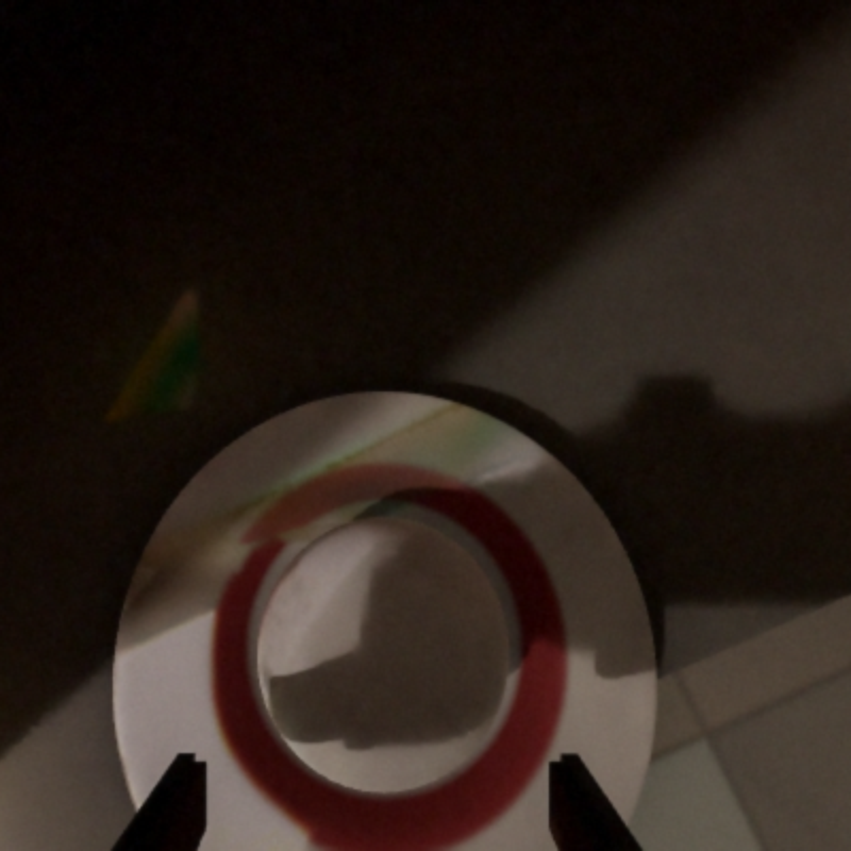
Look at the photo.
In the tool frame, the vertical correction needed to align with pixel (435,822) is 0.039 meters down.
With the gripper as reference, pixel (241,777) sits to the left.
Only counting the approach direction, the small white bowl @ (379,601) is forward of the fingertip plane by 0.026 meters.
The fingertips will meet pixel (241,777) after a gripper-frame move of 0.041 meters left, 0.026 meters down and 0.042 meters forward.
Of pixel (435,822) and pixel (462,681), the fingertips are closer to pixel (462,681).
